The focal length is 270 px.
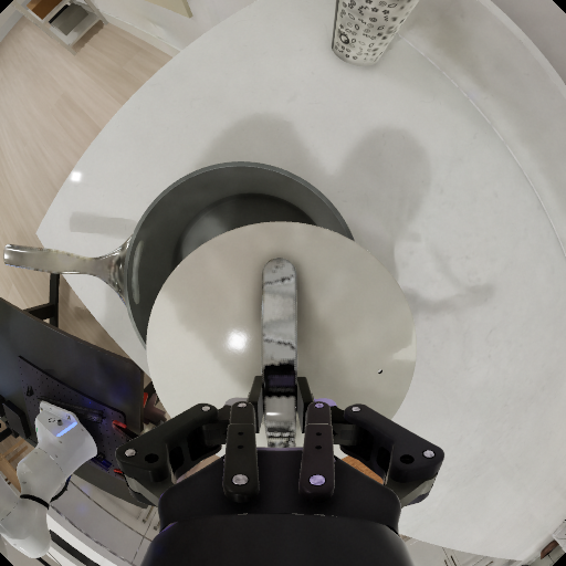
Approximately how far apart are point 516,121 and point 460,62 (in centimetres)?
11.8

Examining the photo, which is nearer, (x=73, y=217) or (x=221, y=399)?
(x=221, y=399)

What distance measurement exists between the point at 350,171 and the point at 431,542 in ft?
2.877

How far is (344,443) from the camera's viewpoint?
0.392 feet

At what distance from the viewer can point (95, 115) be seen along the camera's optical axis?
114.8cm

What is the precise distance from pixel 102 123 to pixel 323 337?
1781mm

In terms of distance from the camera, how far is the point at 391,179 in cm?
29.8

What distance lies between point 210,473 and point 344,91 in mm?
396

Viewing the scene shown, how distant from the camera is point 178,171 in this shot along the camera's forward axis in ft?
0.979

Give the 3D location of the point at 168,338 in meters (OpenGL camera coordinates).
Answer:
(-0.085, -0.041, -0.185)

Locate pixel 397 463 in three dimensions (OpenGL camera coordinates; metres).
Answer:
(0.043, -0.068, -0.079)

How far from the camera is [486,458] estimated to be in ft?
1.155

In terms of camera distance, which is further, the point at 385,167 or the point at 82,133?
the point at 82,133

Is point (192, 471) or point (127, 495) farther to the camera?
point (127, 495)

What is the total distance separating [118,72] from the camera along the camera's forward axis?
111.1cm

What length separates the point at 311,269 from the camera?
6.98 inches

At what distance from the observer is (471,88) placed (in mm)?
259
